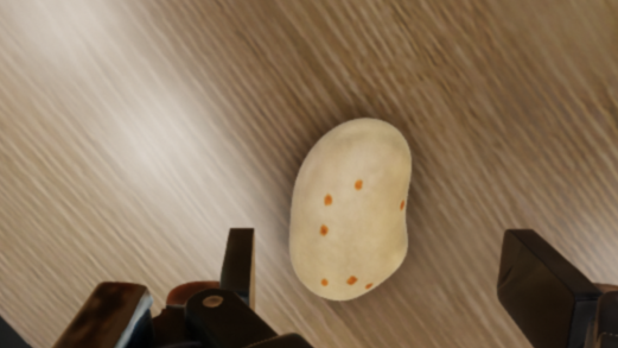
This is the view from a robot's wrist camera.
Width of the potato greater than 2.2 in?
A: Yes
B: No
-> B
Measure longest side of the potato.
A: 4 in
B: 2 in
-> B
Distance of the potato from the lens?
A: 7 in
B: 27 in
C: 14 in
D: 4 in
-> A
